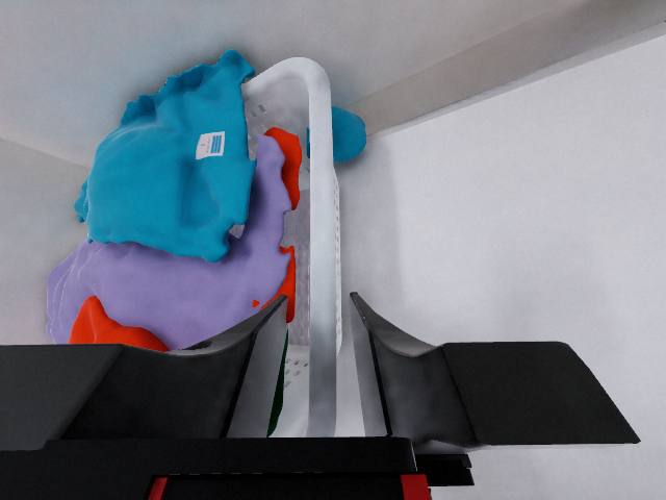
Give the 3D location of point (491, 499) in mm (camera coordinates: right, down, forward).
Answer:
(102, 160, 150)

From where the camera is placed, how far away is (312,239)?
127 millimetres

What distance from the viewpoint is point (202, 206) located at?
0.528 ft

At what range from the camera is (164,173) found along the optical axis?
0.157 meters

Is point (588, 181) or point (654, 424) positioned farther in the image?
point (588, 181)

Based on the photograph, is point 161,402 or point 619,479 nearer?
point 161,402

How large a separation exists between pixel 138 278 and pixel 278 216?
11.2 centimetres

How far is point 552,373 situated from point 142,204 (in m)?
0.204

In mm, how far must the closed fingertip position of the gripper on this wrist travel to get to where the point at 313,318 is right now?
27

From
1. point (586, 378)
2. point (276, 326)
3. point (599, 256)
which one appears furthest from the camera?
point (599, 256)

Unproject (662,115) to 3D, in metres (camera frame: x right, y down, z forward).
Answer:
(0.200, -0.082, 0.141)

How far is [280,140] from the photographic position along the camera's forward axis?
0.184 m

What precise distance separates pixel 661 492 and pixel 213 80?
1.229 ft

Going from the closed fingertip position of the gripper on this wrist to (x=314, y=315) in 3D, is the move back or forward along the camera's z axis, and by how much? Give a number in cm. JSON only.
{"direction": "back", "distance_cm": 2.5}

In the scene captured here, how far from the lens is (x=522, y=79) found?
19.1cm

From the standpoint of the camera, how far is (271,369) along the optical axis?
0.356ft

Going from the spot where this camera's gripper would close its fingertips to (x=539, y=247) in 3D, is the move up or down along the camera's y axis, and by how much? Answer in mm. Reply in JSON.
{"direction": "up", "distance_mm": 26}

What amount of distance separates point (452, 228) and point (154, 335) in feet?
0.763

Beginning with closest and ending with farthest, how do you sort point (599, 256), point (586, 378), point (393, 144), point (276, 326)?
point (586, 378) < point (276, 326) < point (599, 256) < point (393, 144)

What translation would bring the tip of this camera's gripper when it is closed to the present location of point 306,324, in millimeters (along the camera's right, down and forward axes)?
(-18, 50, 90)

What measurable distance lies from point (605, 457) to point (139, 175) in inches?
12.84

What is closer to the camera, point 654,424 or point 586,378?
point 586,378

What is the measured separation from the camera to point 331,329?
0.380 ft

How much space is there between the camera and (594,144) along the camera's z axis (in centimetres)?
15.4

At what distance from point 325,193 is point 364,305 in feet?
0.209

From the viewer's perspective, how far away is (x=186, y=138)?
0.177m

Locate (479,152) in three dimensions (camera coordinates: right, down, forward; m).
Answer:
(0.117, -0.078, 0.187)
